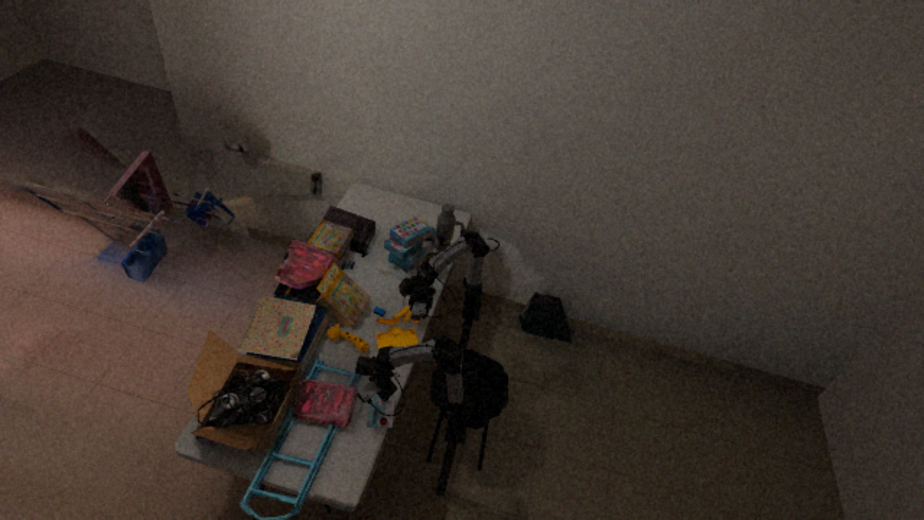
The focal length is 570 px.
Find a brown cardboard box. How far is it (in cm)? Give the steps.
Location: (211, 371)
Opposite edges: (190, 380), (284, 422)
Apparent span = sqrt((284 - 190)^2 + (422 - 380)^2) = 103 px
Physical span: about 35.6 cm
Depth = focal length * physical span / apparent span = 570 * 35.6 / 103 = 197.0 cm
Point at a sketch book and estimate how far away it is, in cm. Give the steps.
Location: (272, 338)
Opposite edges: (250, 323), (306, 333)
Apparent span = sqrt((306 - 250)^2 + (333 - 323)^2) = 57 px
Physical span: about 23.3 cm
Depth = focal length * physical span / apparent span = 570 * 23.3 / 57 = 233.0 cm
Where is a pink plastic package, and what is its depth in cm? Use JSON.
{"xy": [303, 262], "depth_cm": 257.1}
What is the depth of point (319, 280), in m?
2.537
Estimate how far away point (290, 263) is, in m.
2.555
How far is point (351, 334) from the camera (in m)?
2.452
